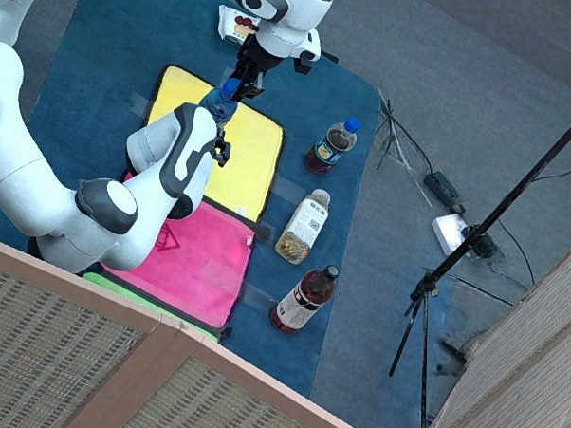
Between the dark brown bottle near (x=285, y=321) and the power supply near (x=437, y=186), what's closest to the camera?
dark brown bottle
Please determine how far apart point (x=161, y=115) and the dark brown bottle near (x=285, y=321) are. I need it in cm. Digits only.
51
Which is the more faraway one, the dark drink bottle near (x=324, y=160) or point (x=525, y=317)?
point (x=525, y=317)
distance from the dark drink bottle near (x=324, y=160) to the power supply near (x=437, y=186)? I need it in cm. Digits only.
139
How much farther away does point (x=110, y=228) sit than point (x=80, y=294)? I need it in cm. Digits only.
85
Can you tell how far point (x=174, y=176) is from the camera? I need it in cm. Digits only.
415
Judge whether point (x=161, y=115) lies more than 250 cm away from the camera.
Yes
